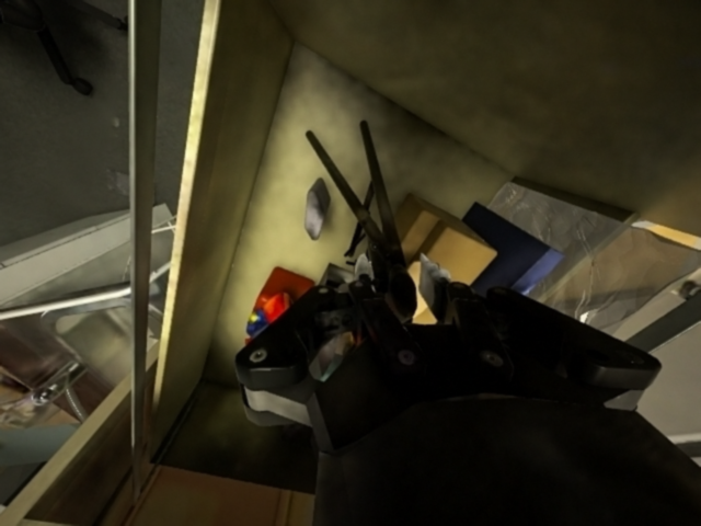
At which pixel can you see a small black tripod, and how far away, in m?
[401, 290], 0.127 m

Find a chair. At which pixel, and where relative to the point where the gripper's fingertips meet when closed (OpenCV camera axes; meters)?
(27, 9), offset (-0.960, -0.737, 0.517)

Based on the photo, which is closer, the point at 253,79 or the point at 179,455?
the point at 253,79

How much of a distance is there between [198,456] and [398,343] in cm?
57.4

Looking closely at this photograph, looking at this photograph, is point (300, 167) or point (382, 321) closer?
point (382, 321)

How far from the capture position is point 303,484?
1.566 ft

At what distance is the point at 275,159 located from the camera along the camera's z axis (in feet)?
1.036

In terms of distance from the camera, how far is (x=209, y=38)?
5.40 inches

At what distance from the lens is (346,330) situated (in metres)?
0.120

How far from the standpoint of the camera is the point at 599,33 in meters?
0.062

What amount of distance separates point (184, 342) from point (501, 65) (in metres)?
0.405

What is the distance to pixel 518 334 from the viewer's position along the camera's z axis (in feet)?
0.379

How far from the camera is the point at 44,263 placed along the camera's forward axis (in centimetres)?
85.9

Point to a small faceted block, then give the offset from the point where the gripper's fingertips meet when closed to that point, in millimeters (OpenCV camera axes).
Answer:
(313,217), offset (-72, -58, 96)

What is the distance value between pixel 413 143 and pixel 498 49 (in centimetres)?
22.9

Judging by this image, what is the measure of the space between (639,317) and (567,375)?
69.3 cm

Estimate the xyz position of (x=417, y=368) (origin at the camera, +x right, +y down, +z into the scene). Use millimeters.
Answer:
(19, 30, 68)

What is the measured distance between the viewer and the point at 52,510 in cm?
23.7

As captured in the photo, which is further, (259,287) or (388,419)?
(259,287)

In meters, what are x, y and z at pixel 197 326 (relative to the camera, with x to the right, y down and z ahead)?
(-0.222, 0.091, 0.348)
